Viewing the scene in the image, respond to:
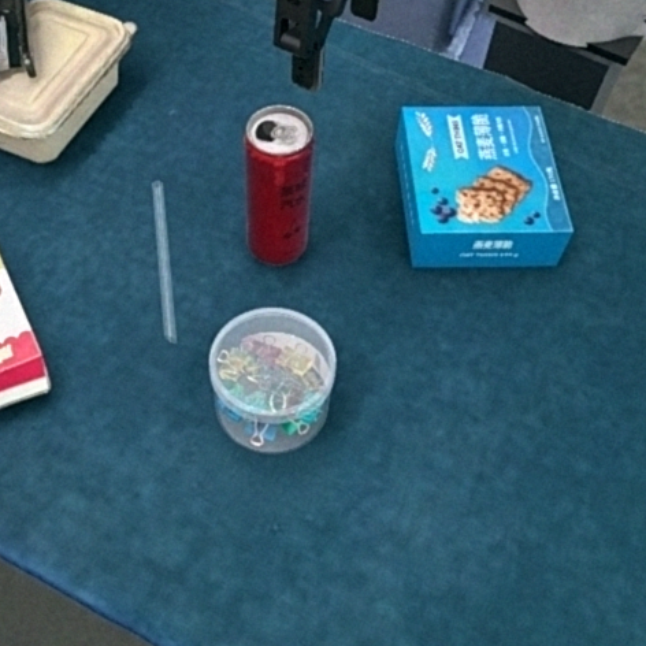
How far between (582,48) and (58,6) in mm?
579

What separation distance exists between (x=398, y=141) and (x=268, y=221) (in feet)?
0.662

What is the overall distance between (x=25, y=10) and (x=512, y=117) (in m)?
0.489

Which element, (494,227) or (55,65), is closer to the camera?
(494,227)

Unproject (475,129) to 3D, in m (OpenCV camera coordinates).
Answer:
(0.146, -0.186, 0.823)

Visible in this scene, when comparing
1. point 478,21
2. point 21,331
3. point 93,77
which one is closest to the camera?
point 21,331

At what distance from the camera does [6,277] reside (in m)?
0.697

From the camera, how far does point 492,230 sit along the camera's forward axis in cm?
75.3

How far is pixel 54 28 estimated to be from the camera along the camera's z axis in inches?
33.55

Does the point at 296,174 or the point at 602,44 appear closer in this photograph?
the point at 296,174

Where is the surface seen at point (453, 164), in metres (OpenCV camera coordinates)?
(0.121, -0.147, 0.795)

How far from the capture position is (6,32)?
2.709 ft

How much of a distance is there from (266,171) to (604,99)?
0.616 metres

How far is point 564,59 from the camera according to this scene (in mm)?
989

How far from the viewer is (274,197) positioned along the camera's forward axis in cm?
69.8

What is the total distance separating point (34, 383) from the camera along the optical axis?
66.1 centimetres

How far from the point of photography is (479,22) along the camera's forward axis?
119.3cm
